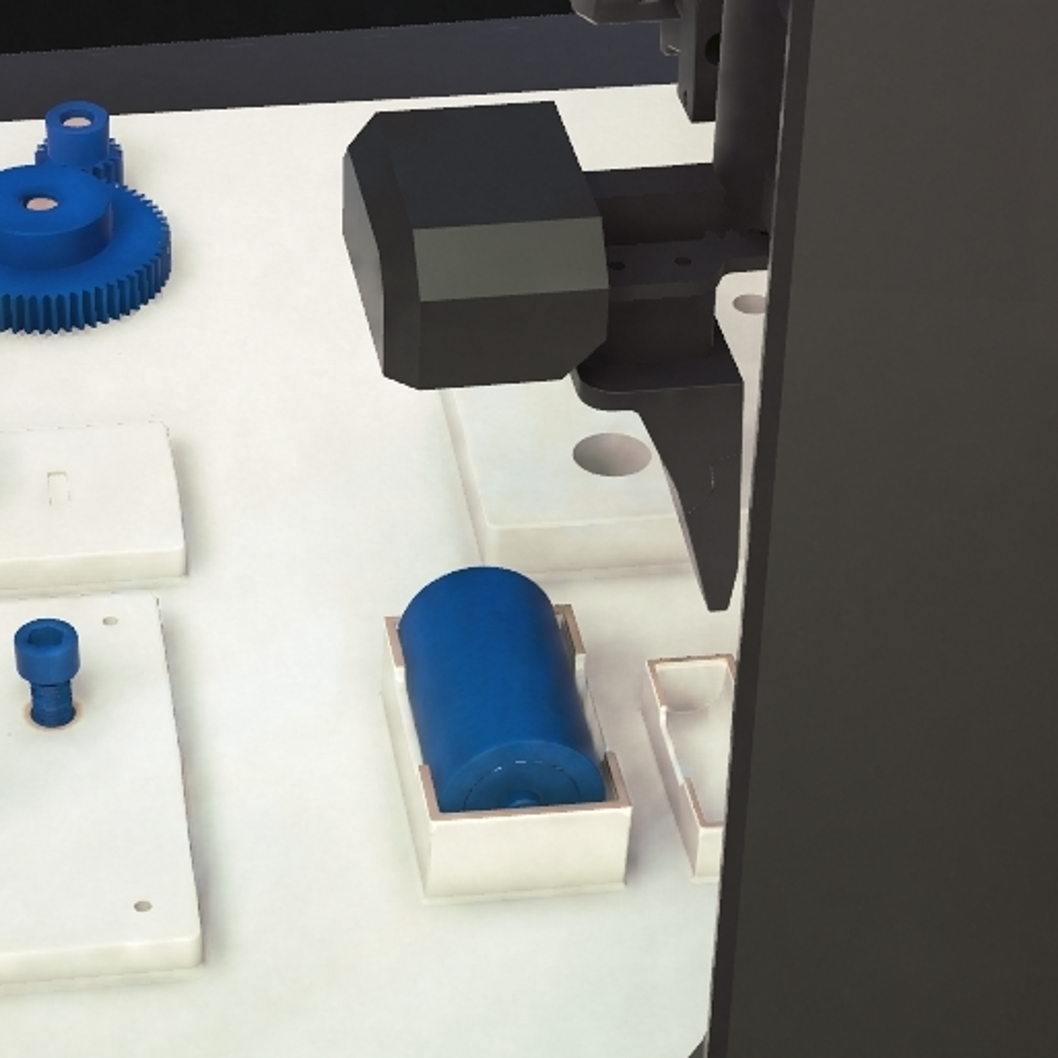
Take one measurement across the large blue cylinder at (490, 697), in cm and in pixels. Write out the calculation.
True size ≈ 3.2 cm
Edge pixels: (414, 719), (572, 674)
Size in pixels = sqrt((572 - 414)^2 + (719 - 674)^2) = 164 px
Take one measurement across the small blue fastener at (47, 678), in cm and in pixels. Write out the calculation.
True size ≈ 2.3 cm
Edge pixels: (47, 618), (47, 728)
Size in pixels = 728 - 618 = 110 px
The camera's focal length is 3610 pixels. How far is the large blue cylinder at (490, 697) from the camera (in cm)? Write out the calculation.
Distance = focal length * true size / size in pixels = 3610 * 3.2 / 164 = 70.4 cm
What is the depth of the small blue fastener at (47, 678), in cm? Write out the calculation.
Distance = focal length * true size / size in pixels = 3610 * 2.3 / 110 = 75.5 cm
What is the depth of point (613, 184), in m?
0.652
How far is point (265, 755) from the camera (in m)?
0.727
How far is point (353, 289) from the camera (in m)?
0.874
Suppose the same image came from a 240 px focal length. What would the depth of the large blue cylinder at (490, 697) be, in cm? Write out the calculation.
Distance = focal length * true size / size in pixels = 240 * 3.2 / 164 = 4.7 cm
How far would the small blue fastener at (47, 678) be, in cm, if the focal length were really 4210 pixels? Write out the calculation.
Distance = focal length * true size / size in pixels = 4210 * 2.3 / 110 = 88.0 cm
